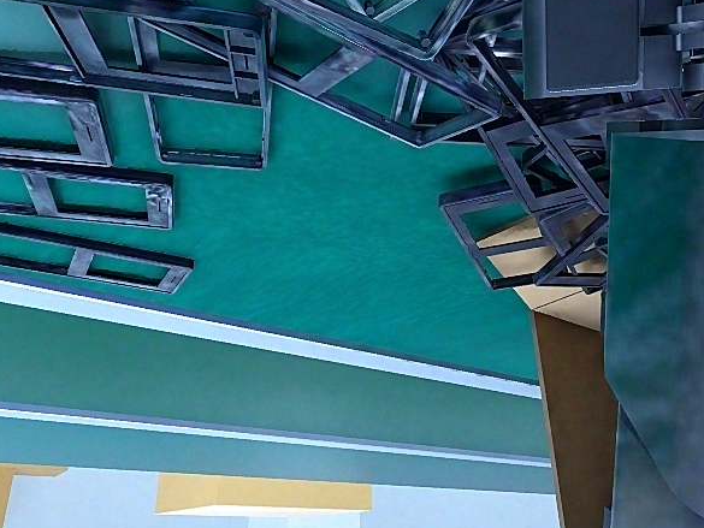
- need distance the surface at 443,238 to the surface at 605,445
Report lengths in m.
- 0.237 meters.
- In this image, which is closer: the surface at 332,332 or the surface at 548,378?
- The surface at 548,378.
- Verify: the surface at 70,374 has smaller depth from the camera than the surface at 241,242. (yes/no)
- No.
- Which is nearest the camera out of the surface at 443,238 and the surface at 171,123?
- The surface at 171,123.
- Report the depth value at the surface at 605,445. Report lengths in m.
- 0.502 meters.
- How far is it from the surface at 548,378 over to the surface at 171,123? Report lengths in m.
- 0.339 meters.
